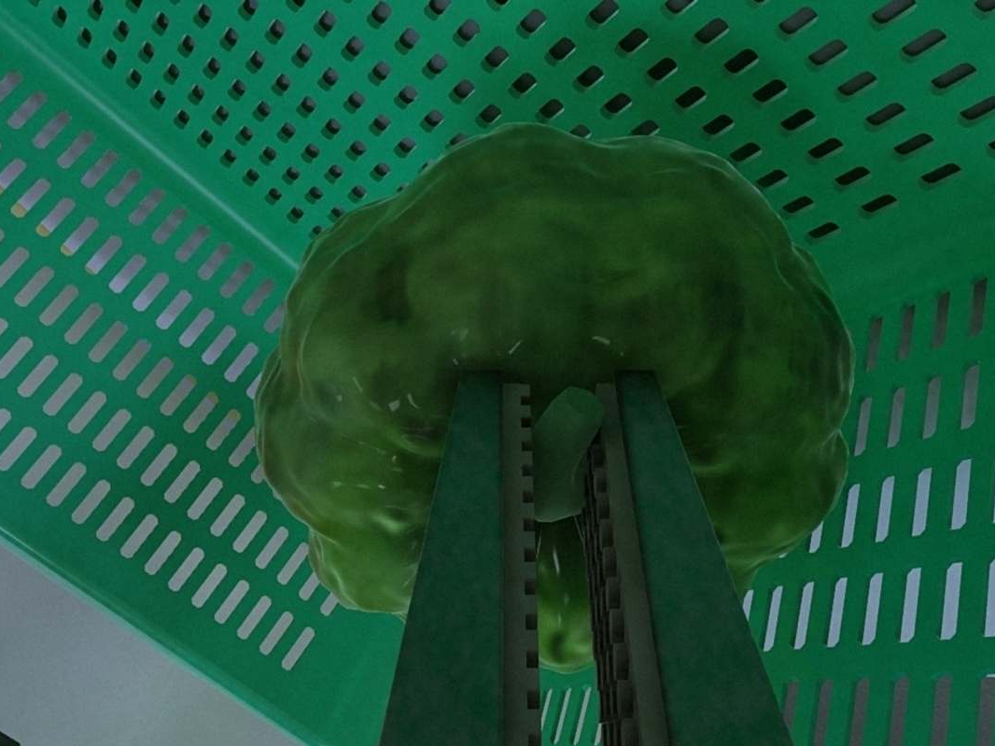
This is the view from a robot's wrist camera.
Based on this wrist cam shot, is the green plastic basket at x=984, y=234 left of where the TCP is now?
No
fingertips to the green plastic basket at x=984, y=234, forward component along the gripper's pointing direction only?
Approximately 0.069 m
